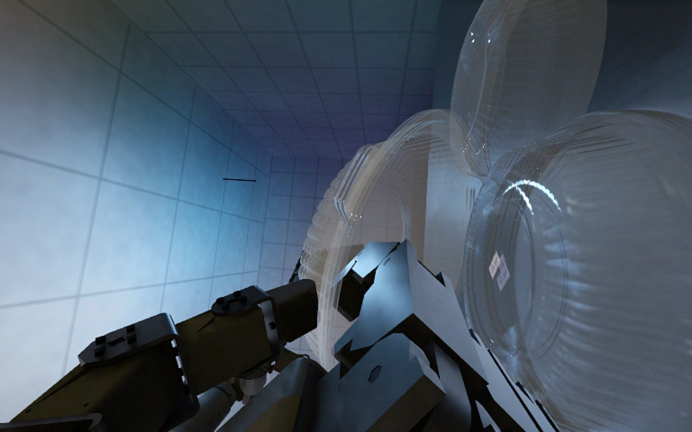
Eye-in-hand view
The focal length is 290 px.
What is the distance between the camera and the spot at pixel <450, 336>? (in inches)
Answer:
2.8 inches
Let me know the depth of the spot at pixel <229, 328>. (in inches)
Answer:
5.3 inches
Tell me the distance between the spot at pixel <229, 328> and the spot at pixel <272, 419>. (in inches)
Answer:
3.1 inches
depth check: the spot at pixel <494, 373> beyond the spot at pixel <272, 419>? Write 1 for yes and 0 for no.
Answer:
1
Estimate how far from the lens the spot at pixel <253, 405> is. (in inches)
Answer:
3.2 inches
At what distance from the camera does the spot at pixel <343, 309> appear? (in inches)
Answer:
6.5 inches
